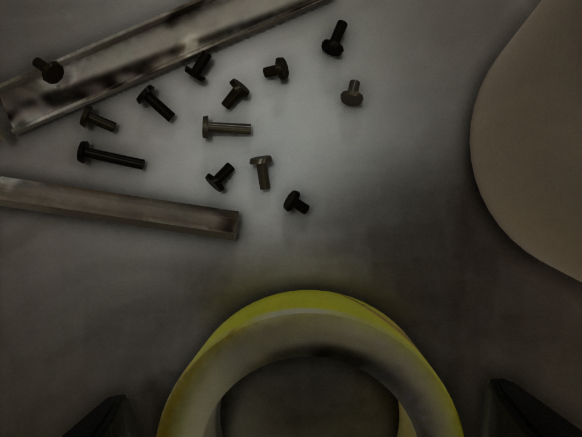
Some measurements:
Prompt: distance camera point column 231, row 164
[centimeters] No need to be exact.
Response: Around 11 cm.

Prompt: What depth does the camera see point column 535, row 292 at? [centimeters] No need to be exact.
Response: Around 11 cm.

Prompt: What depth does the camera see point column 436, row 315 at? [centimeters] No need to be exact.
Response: Around 11 cm.

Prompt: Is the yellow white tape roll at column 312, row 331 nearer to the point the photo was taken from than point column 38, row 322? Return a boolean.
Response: True

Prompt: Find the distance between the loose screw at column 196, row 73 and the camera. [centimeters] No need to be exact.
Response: Around 10 cm.

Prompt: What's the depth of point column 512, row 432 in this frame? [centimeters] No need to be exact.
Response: Around 8 cm.

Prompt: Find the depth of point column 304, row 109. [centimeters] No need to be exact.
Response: Around 11 cm.

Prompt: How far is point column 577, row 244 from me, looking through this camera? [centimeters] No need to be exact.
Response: Around 7 cm.

